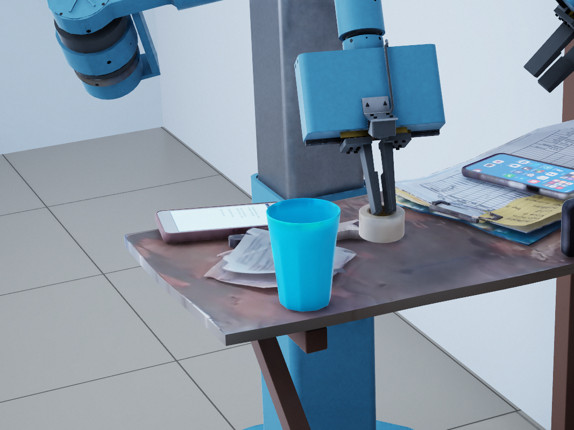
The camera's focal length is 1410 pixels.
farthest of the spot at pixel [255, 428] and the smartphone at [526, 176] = spot at pixel [255, 428]
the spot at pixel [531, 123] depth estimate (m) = 2.9
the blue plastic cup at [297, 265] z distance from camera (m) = 1.4
